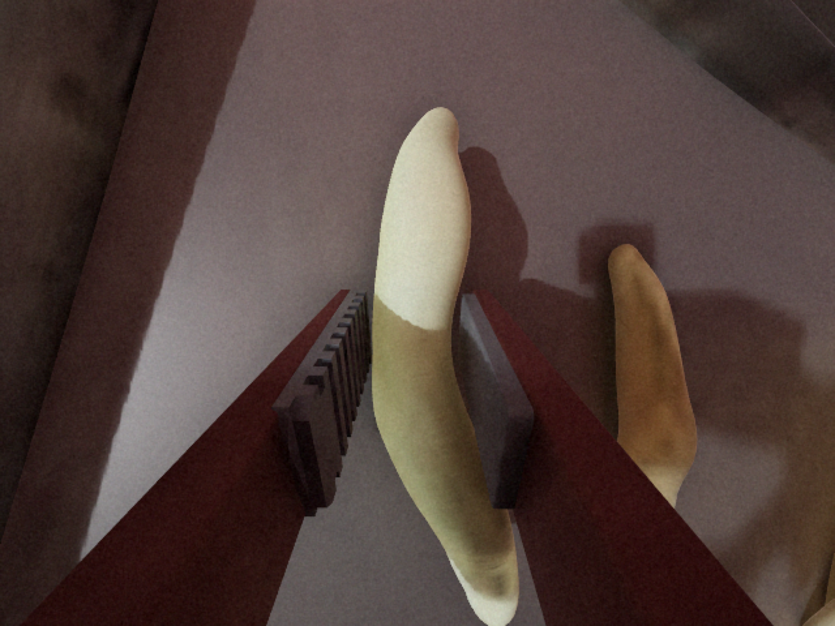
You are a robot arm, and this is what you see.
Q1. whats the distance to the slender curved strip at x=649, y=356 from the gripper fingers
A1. That's about 108 mm.

